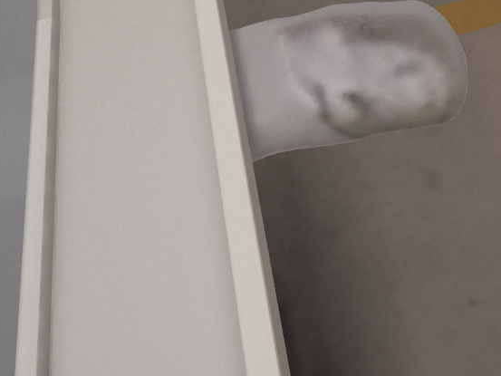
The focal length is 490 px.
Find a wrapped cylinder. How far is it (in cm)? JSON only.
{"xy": [334, 48], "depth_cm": 29.0}
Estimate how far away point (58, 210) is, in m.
0.26
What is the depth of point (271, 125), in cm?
29.4
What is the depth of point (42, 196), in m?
0.26
